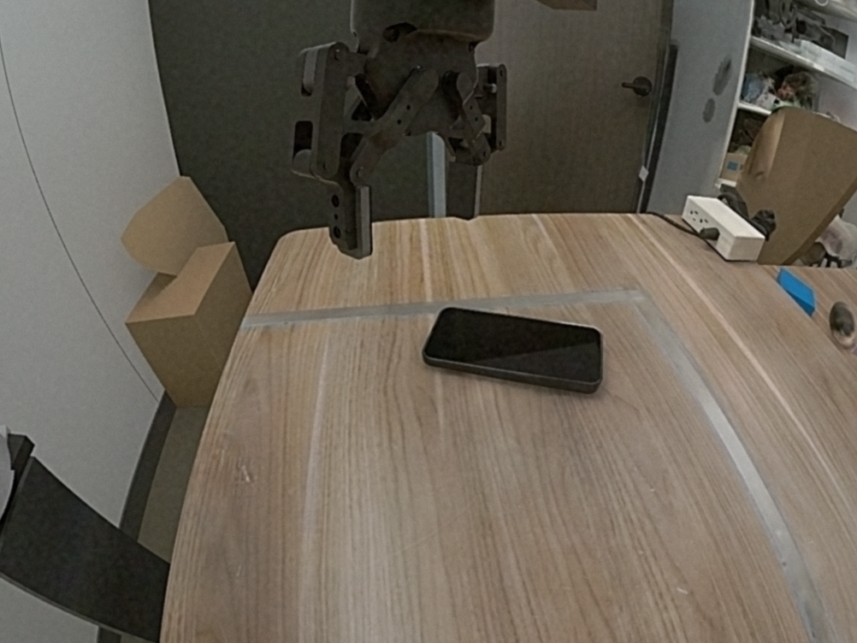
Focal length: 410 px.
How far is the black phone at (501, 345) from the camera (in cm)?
38.7
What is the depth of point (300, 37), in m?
1.238
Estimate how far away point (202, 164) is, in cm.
148.1
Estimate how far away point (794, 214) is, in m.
1.000
